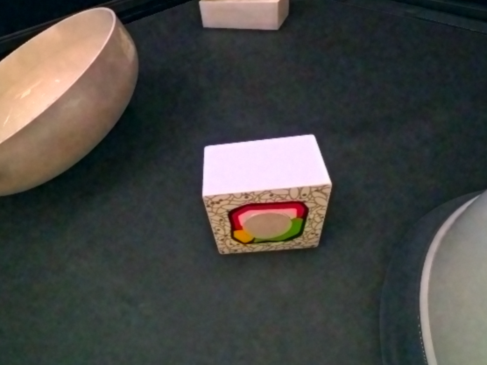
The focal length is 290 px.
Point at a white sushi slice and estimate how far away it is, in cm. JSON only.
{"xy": [248, 207], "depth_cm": 8.6}
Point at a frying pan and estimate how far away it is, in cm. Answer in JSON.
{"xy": [21, 120], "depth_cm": 18.4}
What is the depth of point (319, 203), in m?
0.085
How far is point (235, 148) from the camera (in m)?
0.092
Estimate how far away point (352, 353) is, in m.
0.083
